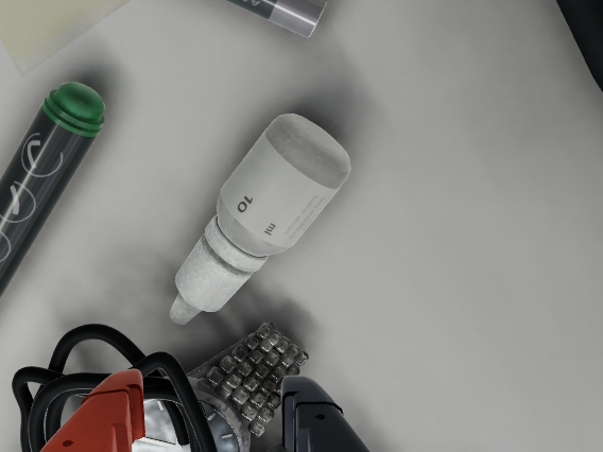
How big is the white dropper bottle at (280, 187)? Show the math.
Actual size ≈ 3.6 cm
Endpoints: (236, 246), (324, 130)
Size in the image = √((324 − 236)² + (246 − 130)²) = 146 px
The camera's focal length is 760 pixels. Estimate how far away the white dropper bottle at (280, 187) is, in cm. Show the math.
Distance = focal length × actual size ÷ size in the image = 760 × 3.6 ÷ 146 = 18.7 cm
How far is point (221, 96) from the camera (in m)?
0.196
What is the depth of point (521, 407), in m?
0.219
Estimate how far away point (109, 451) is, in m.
0.116
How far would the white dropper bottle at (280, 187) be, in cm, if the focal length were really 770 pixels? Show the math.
Distance = focal length × actual size ÷ size in the image = 770 × 3.6 ÷ 146 = 19.0 cm
